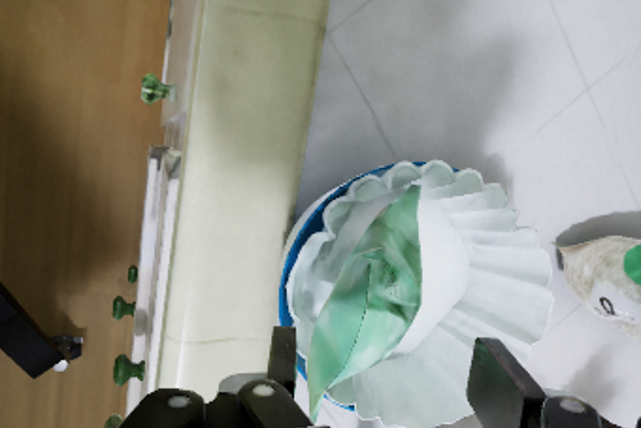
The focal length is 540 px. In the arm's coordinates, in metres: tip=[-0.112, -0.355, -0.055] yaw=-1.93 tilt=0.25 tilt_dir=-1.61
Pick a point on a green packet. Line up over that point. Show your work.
Green packet: pixel (376, 274)
Going straight down, the gripper lands at: (359, 339)
Error right in the picture ≈ 0.001 m
Error up in the picture ≈ 0.025 m
Picture right, in the arm's axes = (cos(yaw), sin(yaw)) = (cos(-1.93), sin(-1.93)) = (-0.352, -0.936)
Picture up, in the arm's axes = (-sin(yaw), cos(yaw)) = (0.936, -0.352)
Move = error right × picture right + error up × picture up = 0.001 × (-0.352, -0.936) + 0.025 × (0.936, -0.352) = (0.023, -0.010) m
Goal = tip + move = (-0.112, -0.355) + (0.023, -0.010) = (-0.089, -0.365) m
Length of the move = √(0.023² + (-0.010)²) = 0.025 m
Already lined up (within 0.02 m)? 0.025 ≥ 0.02, so no
